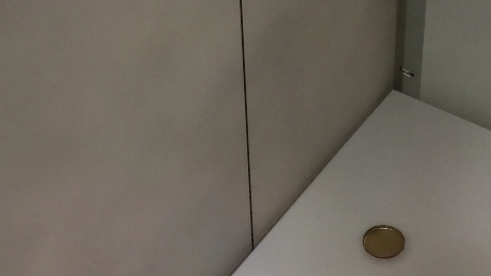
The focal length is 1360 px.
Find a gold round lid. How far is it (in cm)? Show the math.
Location: (385, 244)
Opposite edges: (362, 241), (404, 241)
Span in pixels = 404 − 362 = 42 px
Physical span ≈ 6.6 cm
Depth = focal length × physical span ÷ span in pixels = 1360 × 6.6 ÷ 42 = 213.7 cm
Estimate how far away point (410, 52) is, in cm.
228.1
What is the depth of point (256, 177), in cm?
204.4
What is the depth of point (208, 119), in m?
1.835
